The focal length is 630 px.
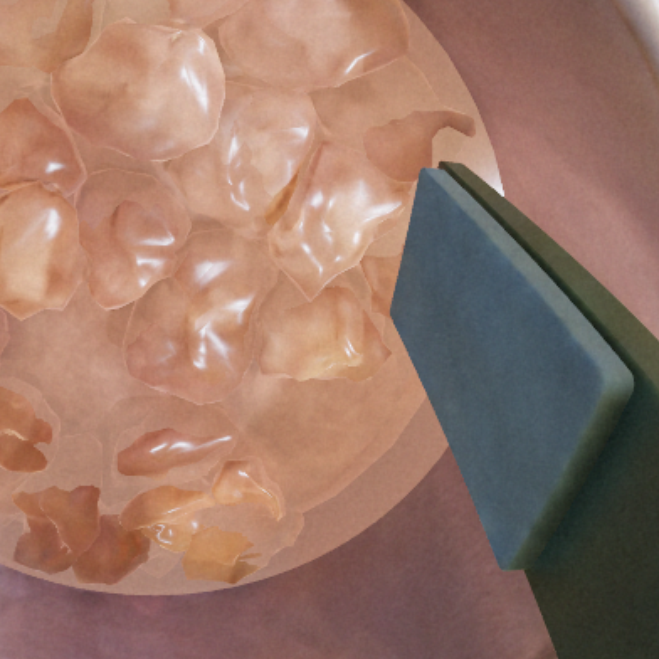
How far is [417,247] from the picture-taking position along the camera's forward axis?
81 mm

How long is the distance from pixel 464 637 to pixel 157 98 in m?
0.18

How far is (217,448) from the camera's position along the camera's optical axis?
0.22 m

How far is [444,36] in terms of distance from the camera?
171 millimetres

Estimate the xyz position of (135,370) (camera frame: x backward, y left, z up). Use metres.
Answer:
(-0.204, 0.065, -0.014)

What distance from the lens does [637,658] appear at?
0.04 m

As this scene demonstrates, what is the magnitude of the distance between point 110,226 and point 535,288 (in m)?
0.16

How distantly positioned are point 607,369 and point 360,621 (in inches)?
7.74

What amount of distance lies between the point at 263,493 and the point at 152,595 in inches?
3.08

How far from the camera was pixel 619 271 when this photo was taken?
0.14 m

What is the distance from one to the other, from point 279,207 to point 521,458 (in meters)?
0.15

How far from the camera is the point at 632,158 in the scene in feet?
0.39

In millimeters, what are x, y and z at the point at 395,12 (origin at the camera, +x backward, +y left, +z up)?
(-164, -22, 89)

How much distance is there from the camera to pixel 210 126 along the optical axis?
0.549 ft

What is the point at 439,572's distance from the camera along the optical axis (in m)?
0.20

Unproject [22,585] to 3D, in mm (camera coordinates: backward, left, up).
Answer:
(-230, 127, -111)

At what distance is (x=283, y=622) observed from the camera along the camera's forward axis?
0.748ft

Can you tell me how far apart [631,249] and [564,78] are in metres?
0.04
